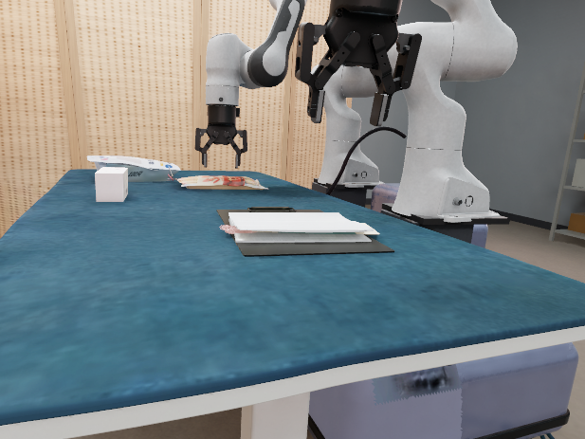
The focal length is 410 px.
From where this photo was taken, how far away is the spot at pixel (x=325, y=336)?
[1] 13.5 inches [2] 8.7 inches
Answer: 1
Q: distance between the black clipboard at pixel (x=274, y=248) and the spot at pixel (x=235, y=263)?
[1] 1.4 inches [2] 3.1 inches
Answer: 2
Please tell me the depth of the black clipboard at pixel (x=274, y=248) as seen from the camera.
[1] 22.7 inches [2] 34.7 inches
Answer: 1
